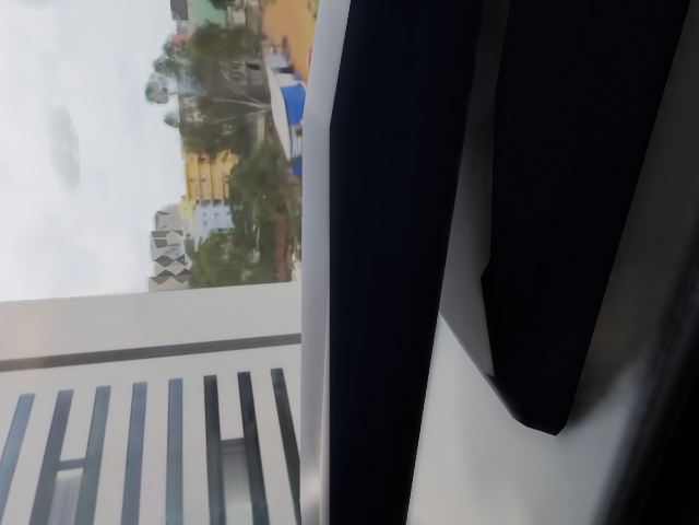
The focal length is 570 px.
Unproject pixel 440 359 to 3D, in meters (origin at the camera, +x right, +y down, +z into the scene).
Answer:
(0.022, 0.023, 0.135)

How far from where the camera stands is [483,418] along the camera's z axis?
11.6 centimetres

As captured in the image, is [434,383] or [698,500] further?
[434,383]

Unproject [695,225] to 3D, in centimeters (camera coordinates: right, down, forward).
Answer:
(3.8, -0.4, 6.3)

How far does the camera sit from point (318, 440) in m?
0.074

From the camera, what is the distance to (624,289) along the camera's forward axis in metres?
0.074

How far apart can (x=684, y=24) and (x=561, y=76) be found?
0.048 feet

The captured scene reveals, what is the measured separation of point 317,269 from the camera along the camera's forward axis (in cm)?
7.0

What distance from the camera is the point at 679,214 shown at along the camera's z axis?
0.065 meters

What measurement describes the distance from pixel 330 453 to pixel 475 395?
0.182 feet

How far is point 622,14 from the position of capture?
0.061m

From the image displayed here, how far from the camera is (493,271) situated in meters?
0.073

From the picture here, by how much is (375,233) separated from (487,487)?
77mm

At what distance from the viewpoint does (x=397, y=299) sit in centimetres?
6.4

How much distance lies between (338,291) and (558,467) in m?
0.053

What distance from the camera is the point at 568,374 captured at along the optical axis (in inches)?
3.29

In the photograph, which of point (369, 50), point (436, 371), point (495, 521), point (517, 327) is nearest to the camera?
point (369, 50)

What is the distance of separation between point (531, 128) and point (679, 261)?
0.075ft

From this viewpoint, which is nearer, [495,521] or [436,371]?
[495,521]

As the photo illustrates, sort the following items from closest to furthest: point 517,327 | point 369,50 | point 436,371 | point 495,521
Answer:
point 369,50 → point 517,327 → point 495,521 → point 436,371

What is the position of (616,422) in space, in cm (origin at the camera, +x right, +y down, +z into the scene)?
(3.6, 2.2, 7.7)

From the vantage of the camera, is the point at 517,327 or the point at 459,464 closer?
the point at 517,327
